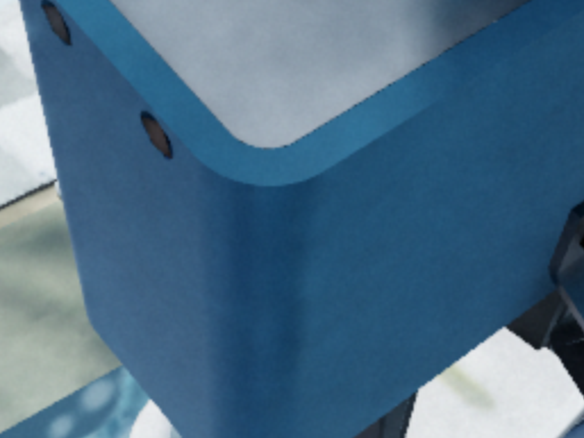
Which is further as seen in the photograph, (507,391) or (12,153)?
(12,153)

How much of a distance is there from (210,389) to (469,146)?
4.8 centimetres

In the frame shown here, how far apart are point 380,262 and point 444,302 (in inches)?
1.17

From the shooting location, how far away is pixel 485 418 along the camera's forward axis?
0.911 ft

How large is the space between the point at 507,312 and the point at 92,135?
0.081 meters

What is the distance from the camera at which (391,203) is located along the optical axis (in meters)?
0.142

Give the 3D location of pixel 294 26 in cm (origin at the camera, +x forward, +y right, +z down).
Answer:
(13.4, 0.0, -1.9)

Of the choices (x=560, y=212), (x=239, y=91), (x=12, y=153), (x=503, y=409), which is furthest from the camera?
(x=12, y=153)

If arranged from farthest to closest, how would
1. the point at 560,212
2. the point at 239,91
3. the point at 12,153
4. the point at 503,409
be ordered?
1. the point at 12,153
2. the point at 503,409
3. the point at 560,212
4. the point at 239,91

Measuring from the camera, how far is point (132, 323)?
0.183 m

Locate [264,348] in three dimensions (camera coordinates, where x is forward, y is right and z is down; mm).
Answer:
(153, -3, 15)

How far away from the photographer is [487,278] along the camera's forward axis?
7.24 inches

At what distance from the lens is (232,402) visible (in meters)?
0.167

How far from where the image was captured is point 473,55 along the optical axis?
0.438 feet

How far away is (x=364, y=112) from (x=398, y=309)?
0.150 feet

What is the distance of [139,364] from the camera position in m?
0.194

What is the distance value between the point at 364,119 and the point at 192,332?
44 millimetres

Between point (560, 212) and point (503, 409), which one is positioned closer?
point (560, 212)

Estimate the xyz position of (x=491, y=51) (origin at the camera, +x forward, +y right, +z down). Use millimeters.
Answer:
(134, 20, -17)

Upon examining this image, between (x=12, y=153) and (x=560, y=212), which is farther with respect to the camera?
(x=12, y=153)

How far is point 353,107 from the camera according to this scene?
12.9cm

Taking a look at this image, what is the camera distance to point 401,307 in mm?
169
